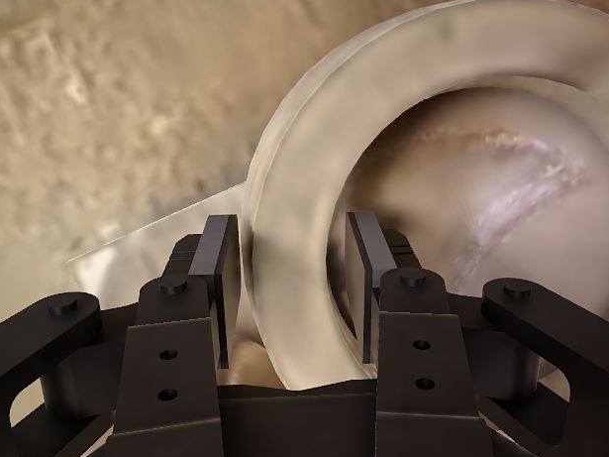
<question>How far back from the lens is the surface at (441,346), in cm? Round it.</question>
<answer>Approximately 9 centimeters.</answer>
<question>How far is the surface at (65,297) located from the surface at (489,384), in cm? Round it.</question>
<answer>About 8 centimeters, straight-line.</answer>
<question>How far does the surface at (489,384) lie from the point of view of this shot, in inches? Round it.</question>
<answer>4 inches from the camera.</answer>
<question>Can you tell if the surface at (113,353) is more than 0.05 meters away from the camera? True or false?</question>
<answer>True</answer>
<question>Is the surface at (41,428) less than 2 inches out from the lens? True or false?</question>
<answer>False</answer>
